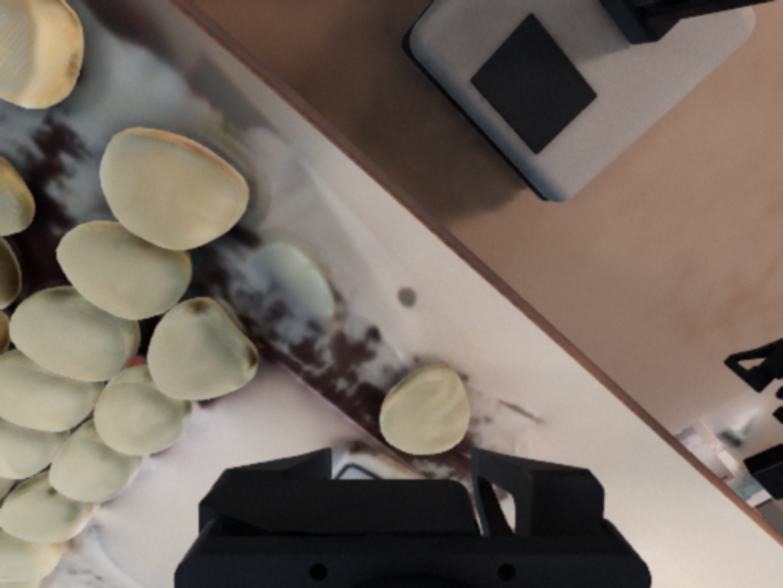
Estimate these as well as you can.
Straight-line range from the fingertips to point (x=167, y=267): 0.137 metres.
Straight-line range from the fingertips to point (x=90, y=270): 0.163 metres.
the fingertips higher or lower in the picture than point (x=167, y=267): Lower.
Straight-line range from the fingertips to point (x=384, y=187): 0.125 metres.
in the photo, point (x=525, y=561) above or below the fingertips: Below.
